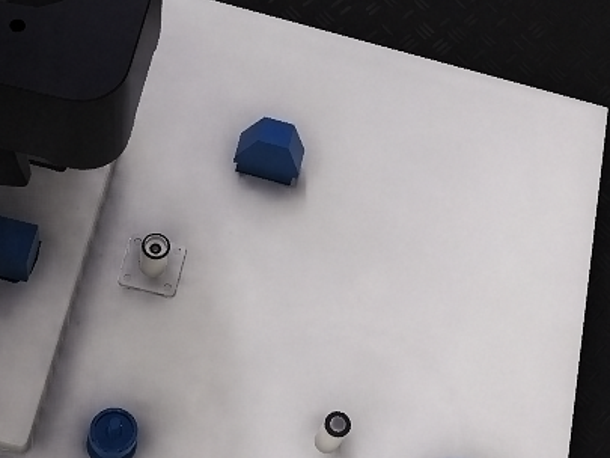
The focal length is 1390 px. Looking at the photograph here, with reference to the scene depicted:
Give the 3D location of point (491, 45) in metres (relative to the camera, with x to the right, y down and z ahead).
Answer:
(0.067, -0.066, 0.499)

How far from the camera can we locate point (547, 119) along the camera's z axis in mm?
481

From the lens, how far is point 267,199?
1.480 ft

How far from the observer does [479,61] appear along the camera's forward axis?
1.626 feet

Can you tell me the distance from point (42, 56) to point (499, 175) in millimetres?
221

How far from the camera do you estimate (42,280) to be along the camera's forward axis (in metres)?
0.419

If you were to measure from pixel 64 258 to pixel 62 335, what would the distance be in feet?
0.075

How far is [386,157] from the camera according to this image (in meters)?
0.465

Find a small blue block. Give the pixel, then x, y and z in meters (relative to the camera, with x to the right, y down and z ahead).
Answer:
(280, 145), at (-0.007, -0.026, 0.430)

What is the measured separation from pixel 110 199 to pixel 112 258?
20mm

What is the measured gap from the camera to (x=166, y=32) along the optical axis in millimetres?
470

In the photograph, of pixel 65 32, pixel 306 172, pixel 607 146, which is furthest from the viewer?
pixel 607 146

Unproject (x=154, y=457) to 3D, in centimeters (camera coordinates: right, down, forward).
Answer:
(-4.4, 6.6, 41.2)

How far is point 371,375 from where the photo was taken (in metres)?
0.433

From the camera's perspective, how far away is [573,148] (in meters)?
0.478

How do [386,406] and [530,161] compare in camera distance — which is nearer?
[386,406]

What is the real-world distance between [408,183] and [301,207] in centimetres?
3.8

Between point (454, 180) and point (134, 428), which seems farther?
point (454, 180)

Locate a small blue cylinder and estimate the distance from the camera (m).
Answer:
(107, 442), 0.398 m
